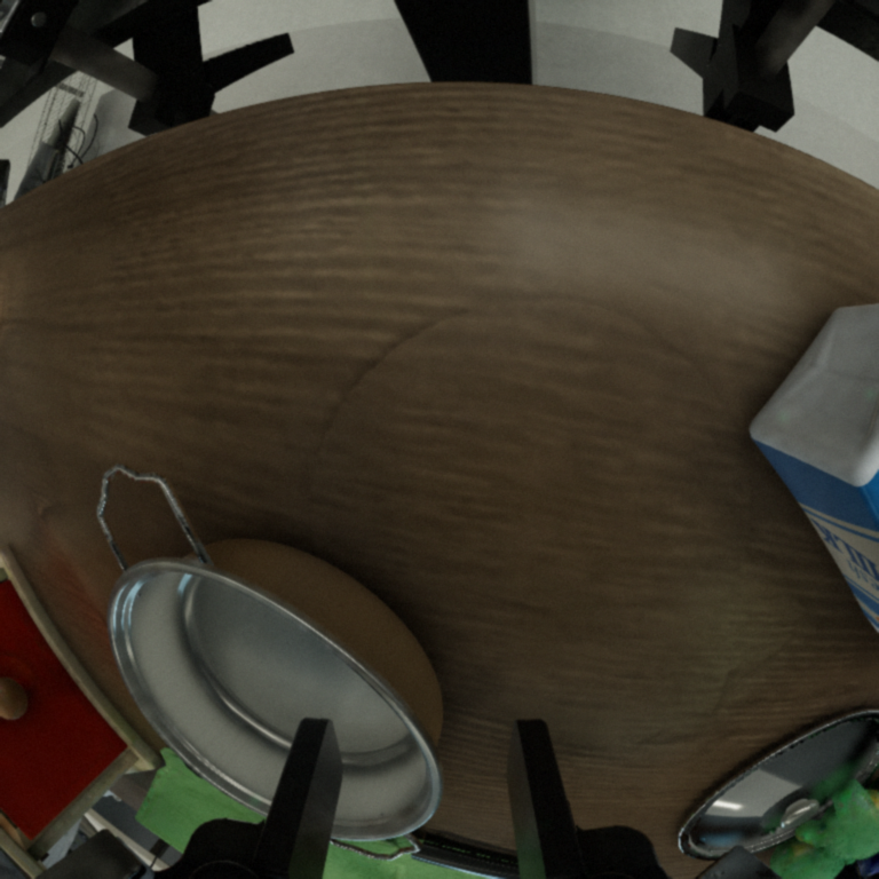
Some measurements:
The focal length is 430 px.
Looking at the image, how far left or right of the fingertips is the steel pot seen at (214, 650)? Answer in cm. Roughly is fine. Estimate: 7 cm left.
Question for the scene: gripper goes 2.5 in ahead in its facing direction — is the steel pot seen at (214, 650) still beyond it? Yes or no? No.
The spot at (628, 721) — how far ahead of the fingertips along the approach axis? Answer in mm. Around 14 mm to go.
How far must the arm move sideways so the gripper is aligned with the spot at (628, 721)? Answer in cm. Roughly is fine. My estimate is 6 cm right.
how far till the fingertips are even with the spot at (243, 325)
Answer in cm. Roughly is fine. Approx. 4 cm.
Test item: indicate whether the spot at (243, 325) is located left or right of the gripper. Left for the spot at (243, 325).
